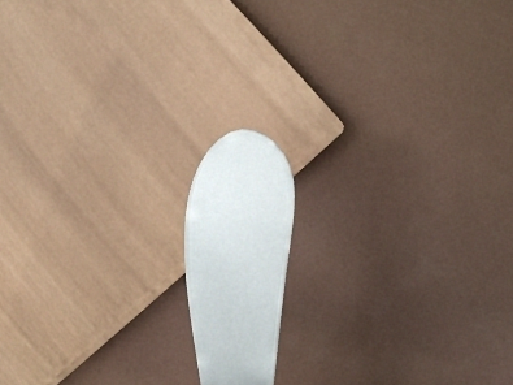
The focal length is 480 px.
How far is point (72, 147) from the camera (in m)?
0.201
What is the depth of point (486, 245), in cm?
21.8
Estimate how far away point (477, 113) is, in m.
0.215
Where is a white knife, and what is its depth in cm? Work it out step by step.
Position in the image: (222, 312)
Edge pixels: (191, 323), (279, 331)
Apparent size = √((279 − 191)² + (331 − 323)²) = 88 px
Real size ≈ 2.2 cm
Distance = focal length × real size ÷ apparent size = 480 × 2.2 ÷ 88 = 12.0 cm
